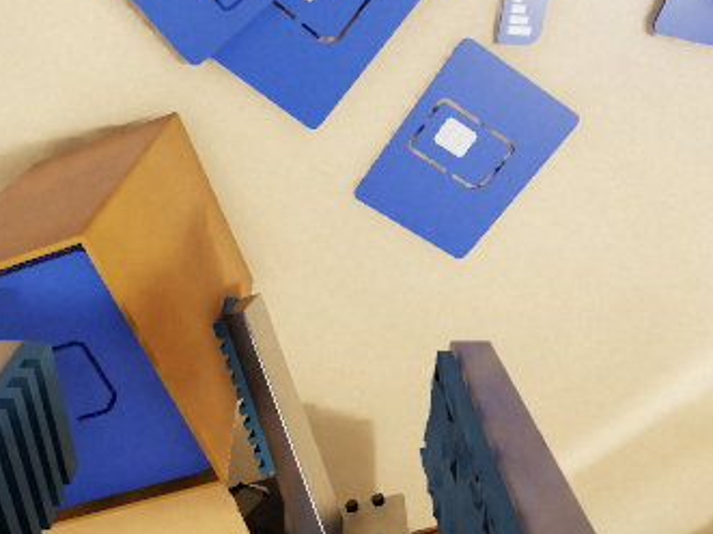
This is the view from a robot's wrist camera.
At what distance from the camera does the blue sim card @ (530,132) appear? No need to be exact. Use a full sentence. The range from the camera to the blue sim card @ (530,132) is 18 centimetres.
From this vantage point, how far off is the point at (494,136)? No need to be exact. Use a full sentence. Relative to the camera, the point at (494,136) sits at a depth of 18 centimetres.
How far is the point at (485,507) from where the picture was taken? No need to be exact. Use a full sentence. The z-distance from the camera to the point at (485,507) is 6 centimetres.
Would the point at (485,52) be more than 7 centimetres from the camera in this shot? yep
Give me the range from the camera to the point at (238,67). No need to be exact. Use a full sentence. The distance between the lens and the point at (238,67) is 16 centimetres.
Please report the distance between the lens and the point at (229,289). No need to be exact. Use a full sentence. The image puts the point at (229,289) at a depth of 16 centimetres.
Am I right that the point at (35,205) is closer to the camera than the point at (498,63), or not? yep
